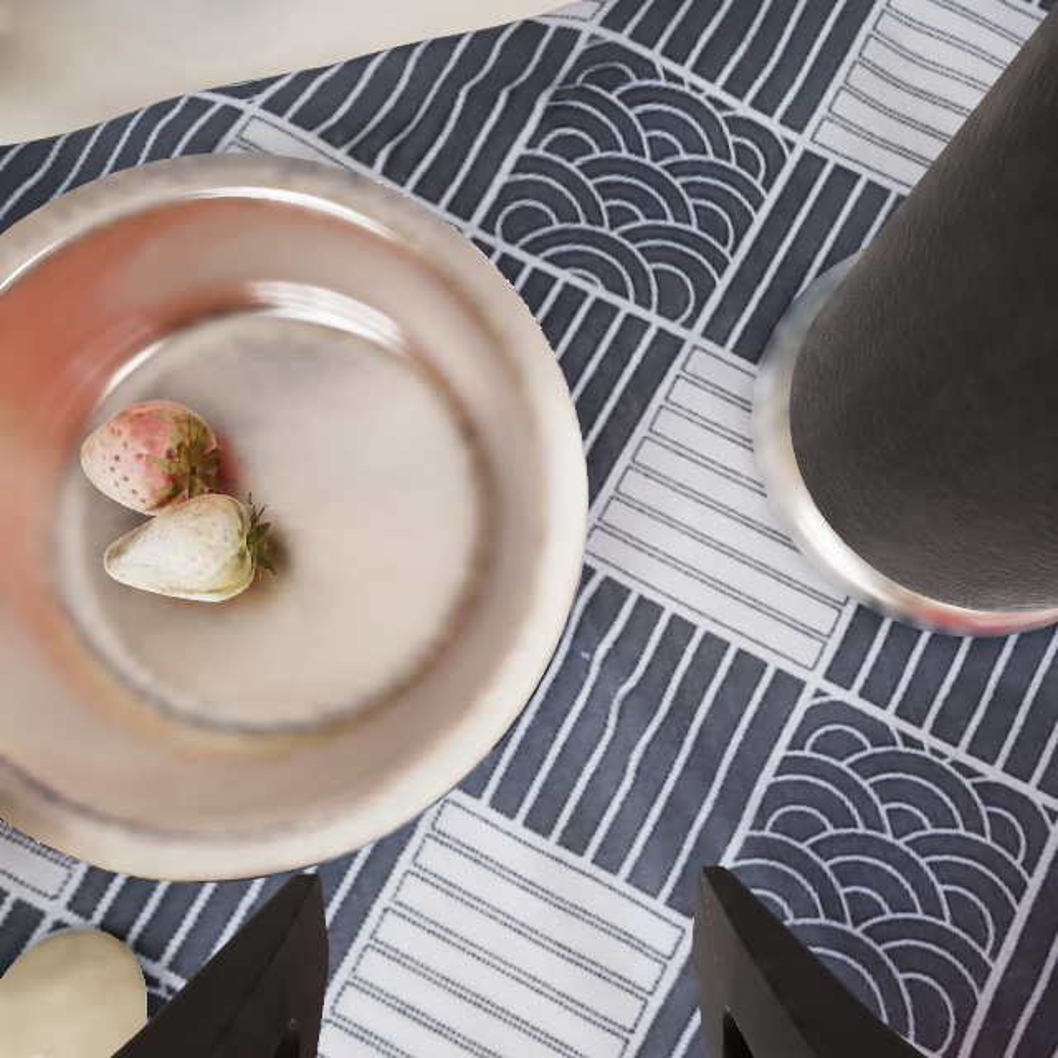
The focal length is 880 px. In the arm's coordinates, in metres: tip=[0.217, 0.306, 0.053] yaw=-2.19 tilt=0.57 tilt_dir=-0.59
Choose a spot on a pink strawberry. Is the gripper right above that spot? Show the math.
Pink strawberry: at (157, 470)
Going straight down, the gripper lands at: (520, 781)
Gap right in the image: about -0.094 m
Gap up in the image: about 0.082 m
Image right, in the arm's axes = (cos(yaw), sin(yaw)) = (cos(-2.19), sin(-2.19)) = (-0.580, -0.814)
Image up, in the arm's axes = (-sin(yaw), cos(yaw)) = (0.814, -0.580)
Move = gap right * image right + gap up * image up = -0.094 * (-0.580, -0.814) + 0.082 * (0.814, -0.580) = (0.121, 0.029) m
Target = tip + move = (0.217, 0.306) + (0.121, 0.029) = (0.338, 0.335) m
Length of the move = sqrt(0.121^2 + 0.029^2) = 0.124 m
Lined up (within 0.02 m)? 0.124 >= 0.02, so no
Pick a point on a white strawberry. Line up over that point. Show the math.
White strawberry: at (220, 549)
Going straight down, the gripper lands at: (520, 781)
Gap right in the image: about -0.077 m
Gap up in the image: about 0.061 m
Image right, in the arm's axes = (cos(yaw), sin(yaw)) = (cos(-2.19), sin(-2.19)) = (-0.580, -0.814)
Image up, in the arm's axes = (-sin(yaw), cos(yaw)) = (0.814, -0.580)
Move = gap right * image right + gap up * image up = -0.077 * (-0.580, -0.814) + 0.061 * (0.814, -0.580) = (0.094, 0.027) m
Target = tip + move = (0.217, 0.306) + (0.094, 0.027) = (0.311, 0.333) m
Length of the move = sqrt(0.094^2 + 0.027^2) = 0.098 m
Lined up to begin with (within 0.02 m)? 0.098 >= 0.02, so no
